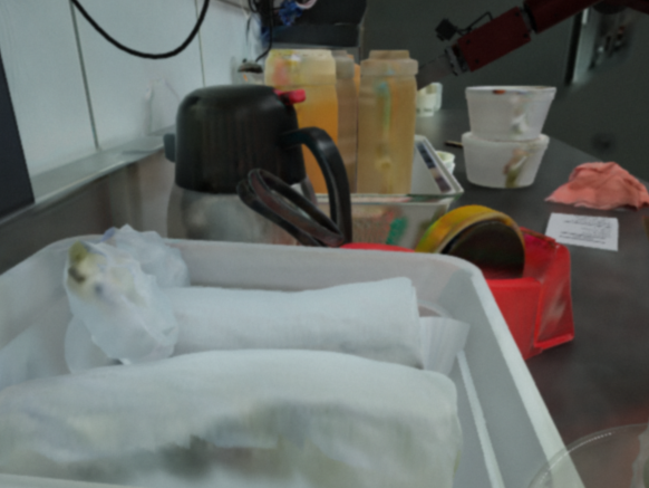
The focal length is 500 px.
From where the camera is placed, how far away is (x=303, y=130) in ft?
1.124

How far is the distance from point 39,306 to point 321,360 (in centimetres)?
14.8

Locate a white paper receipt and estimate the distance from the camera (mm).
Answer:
[557,228], 633 mm

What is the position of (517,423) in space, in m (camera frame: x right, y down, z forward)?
(0.058, 0.054, 0.150)

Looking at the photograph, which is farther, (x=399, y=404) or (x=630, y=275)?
(x=630, y=275)

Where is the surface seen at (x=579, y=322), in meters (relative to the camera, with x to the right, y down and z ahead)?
(0.220, 0.067, 0.431)

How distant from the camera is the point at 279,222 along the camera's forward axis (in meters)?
0.312

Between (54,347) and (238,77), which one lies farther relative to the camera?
(238,77)

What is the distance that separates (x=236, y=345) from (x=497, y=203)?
64.3cm

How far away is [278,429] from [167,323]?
0.237 ft

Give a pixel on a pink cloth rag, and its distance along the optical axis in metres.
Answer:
(579, 187), 0.766 metres

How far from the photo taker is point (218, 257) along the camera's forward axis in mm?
260

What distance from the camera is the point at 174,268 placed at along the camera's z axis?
0.815 ft

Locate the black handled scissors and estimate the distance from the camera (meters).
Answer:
(274, 210), 0.275 meters

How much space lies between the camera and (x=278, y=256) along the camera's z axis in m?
0.257

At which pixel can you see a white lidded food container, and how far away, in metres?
[514,120], 0.802 metres

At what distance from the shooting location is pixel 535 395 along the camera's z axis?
153mm

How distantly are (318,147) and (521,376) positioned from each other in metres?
0.218

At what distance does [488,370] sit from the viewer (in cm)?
18.1

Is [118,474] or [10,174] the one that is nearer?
[118,474]

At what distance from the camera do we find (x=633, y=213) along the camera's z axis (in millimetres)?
708
